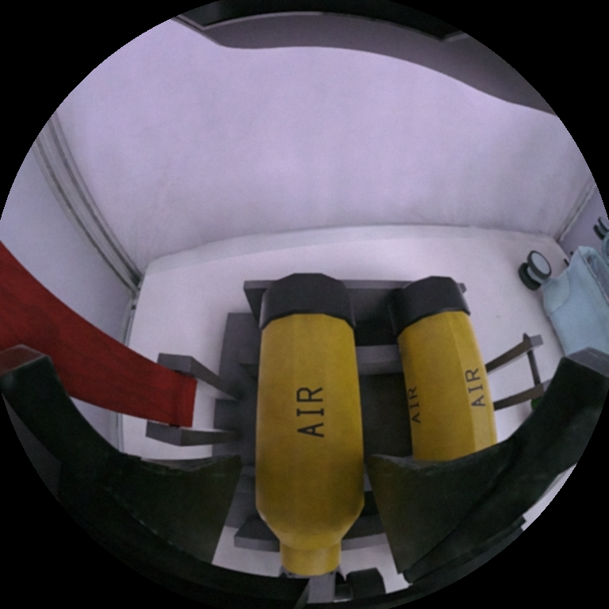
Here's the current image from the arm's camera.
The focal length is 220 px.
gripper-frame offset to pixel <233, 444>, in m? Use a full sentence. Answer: The TCP reaches pixel <233, 444> after a tool-frame translation of 0.05 m to the left, 0.03 m down and 0.04 m forward.
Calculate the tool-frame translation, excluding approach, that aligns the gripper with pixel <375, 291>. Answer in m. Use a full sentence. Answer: To center pixel <375, 291> on the tool axis, the gripper moves 0.05 m to the right and 0.08 m up.
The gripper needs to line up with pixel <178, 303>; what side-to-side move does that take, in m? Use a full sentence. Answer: The side offset from the fingertips to pixel <178, 303> works out to 0.14 m to the left.
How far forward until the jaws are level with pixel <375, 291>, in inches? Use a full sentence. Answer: The approach depth from the fingertips to pixel <375, 291> is about 3 in.
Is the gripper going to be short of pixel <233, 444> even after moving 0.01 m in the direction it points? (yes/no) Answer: Yes.
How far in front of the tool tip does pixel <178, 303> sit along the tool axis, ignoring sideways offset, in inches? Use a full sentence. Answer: The forward distance from the fingertips along the approach axis to pixel <178, 303> is 5 in.
